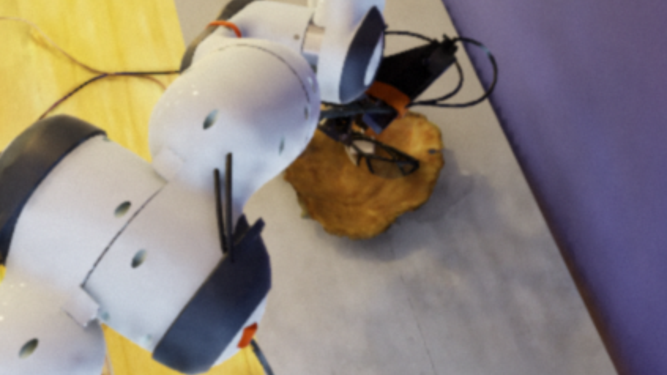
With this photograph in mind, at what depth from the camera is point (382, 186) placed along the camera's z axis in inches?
50.84

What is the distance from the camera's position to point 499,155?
4.334ft

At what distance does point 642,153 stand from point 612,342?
0.373m

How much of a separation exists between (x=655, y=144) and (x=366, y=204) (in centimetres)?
46.8

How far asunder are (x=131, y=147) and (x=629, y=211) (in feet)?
5.069

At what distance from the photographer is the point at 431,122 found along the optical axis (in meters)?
1.300

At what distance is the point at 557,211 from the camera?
50.04 inches

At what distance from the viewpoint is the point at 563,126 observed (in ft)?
3.752

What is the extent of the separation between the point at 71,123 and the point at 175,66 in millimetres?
1866

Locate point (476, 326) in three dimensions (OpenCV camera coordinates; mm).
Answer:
(194, 189, 1190)

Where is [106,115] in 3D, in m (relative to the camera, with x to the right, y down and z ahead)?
(-0.630, -0.199, 2.342)

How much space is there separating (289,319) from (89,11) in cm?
165.2

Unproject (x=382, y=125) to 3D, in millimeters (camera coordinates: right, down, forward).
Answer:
(56, -73, 1006)

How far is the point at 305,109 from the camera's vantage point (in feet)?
2.192

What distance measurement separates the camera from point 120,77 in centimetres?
240.4

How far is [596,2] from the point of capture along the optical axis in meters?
0.939

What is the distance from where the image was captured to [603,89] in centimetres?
99.2
